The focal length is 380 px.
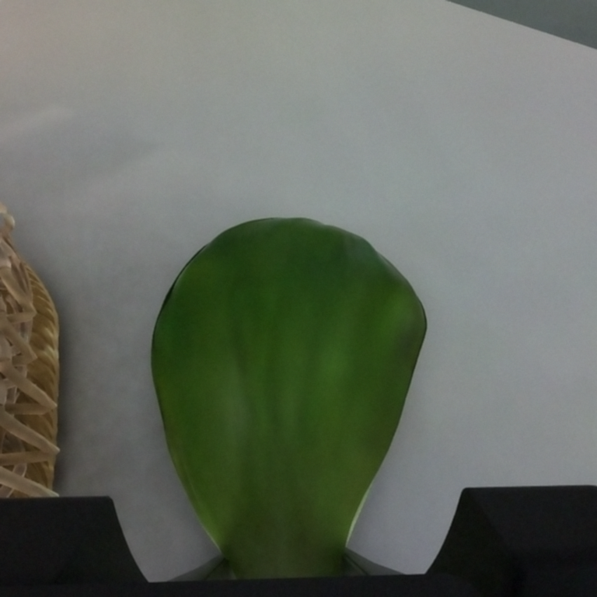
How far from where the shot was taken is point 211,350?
4.95 inches

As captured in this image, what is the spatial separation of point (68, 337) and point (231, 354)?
119 mm

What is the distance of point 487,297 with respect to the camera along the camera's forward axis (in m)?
0.223

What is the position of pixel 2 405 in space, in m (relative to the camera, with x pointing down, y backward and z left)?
(0.034, -0.119, 0.093)

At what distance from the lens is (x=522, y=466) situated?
0.574ft

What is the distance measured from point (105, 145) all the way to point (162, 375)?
8.55 inches

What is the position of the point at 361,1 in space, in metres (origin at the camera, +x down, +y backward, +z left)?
(-0.327, -0.418, -0.069)

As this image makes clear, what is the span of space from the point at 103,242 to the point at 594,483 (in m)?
0.283

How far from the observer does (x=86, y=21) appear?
36.0 centimetres

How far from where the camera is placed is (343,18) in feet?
1.296

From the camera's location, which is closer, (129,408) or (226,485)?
(226,485)

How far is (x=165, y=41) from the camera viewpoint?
1.147 ft

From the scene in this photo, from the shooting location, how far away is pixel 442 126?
1.010 feet

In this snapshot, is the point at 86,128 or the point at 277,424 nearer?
the point at 277,424

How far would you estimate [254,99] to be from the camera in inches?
12.24

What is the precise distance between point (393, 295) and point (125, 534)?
0.143 meters

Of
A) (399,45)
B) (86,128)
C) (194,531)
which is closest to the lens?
(194,531)
